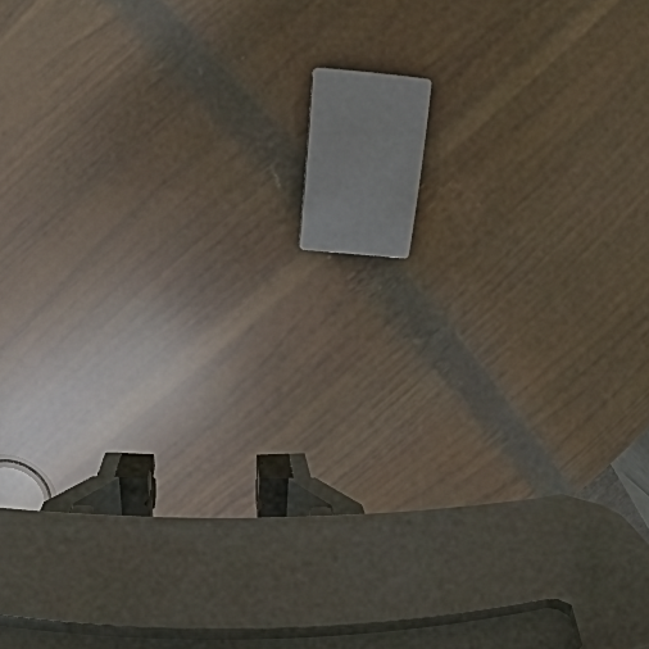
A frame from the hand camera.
(1) Is it the thin rectangular slab near (379,141) or point (207,552) that's farther from the camera?
Solution: the thin rectangular slab near (379,141)
(2) Tell me the distance between the thin rectangular slab near (379,141) and point (358,143). [millimetres]
Solution: about 9 millimetres
(3) Would you say point (204,166) is behind point (493,459), depth-wise, from the camera's view? (Y/N)
Solution: N
(4) What's the depth of point (631,353) in this frame? [millimetres]
Solution: about 337 millimetres
(5) is point (132,467) nearer to camera compared to point (46,525)
(Y/N)
Solution: N
